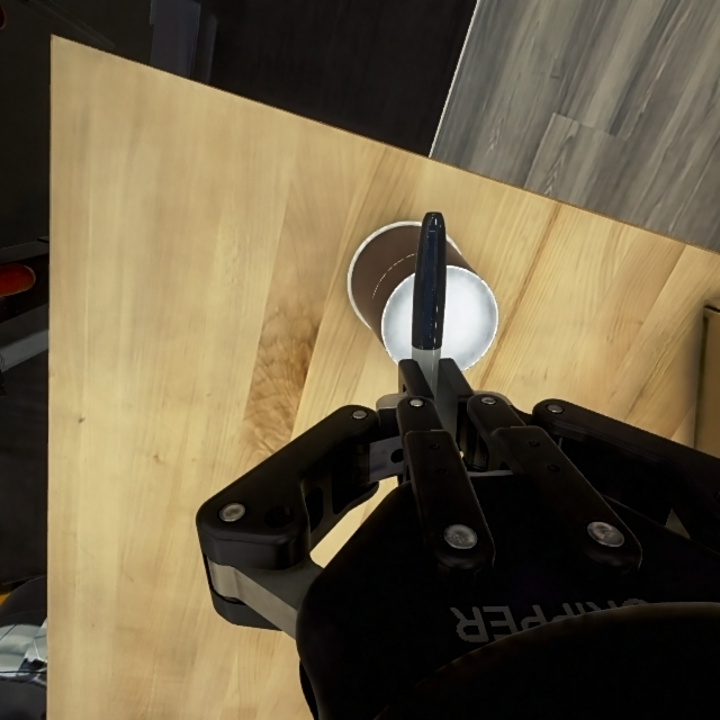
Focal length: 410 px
range to pixel (537, 233) (cm) = 30
distance from camera to pixel (577, 173) (cm) = 111
nearer item, pixel (210, 267) vs pixel (608, 207) = pixel (210, 267)
pixel (441, 257) camera range (cm) = 15
distance camera to pixel (272, 352) (cm) = 33
